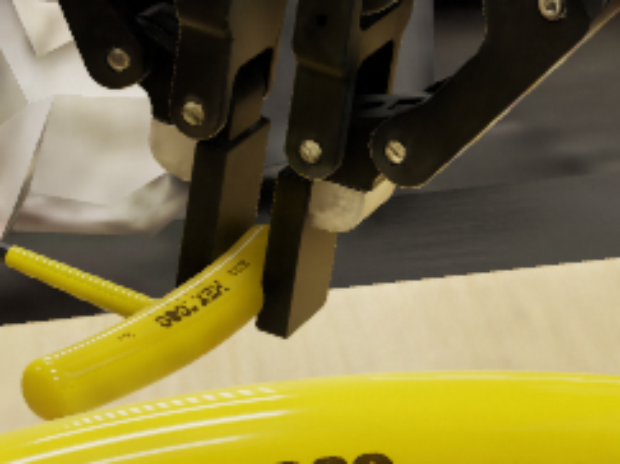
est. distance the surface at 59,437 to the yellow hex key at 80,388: 0.356 meters
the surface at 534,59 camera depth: 0.647 meters
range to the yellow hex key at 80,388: 0.656 meters
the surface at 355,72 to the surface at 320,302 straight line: 0.063 meters
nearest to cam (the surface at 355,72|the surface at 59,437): The surface at 59,437
